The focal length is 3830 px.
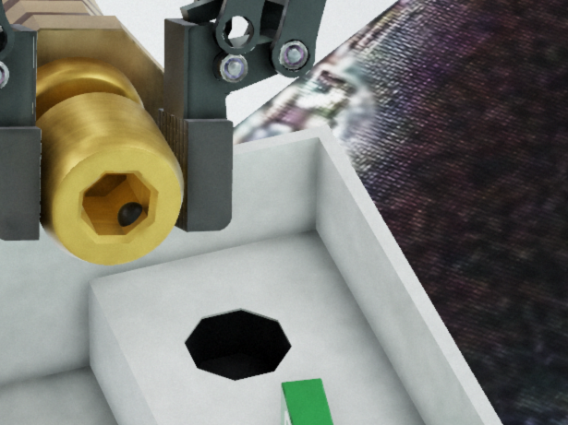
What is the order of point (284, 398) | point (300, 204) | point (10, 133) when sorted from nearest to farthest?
point (10, 133)
point (284, 398)
point (300, 204)

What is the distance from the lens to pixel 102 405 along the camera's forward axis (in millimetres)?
699

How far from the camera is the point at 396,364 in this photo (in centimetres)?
67.5

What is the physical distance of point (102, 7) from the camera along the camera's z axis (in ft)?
2.912

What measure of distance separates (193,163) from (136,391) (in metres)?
0.071

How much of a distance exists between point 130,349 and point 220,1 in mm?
84

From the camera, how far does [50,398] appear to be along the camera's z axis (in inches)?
27.58

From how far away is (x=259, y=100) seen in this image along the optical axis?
2.846 feet

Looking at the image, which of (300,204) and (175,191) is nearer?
(175,191)

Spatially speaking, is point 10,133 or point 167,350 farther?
point 167,350

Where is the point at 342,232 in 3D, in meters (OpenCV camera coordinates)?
(0.010, 0.004, 0.690)

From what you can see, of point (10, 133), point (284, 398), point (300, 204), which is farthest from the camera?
point (300, 204)

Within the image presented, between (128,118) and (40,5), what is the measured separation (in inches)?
1.69

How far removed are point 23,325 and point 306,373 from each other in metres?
0.055

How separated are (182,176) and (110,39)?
0.031 meters

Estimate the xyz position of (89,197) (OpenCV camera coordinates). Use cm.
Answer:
(-3.2, -0.2, 62.7)

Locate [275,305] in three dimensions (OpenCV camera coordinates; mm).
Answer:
(-1, 17, 689)

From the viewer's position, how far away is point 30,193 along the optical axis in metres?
0.610

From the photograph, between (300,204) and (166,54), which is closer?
(166,54)

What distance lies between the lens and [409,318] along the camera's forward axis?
0.662 metres

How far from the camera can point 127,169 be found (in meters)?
0.610

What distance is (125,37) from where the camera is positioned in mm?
635
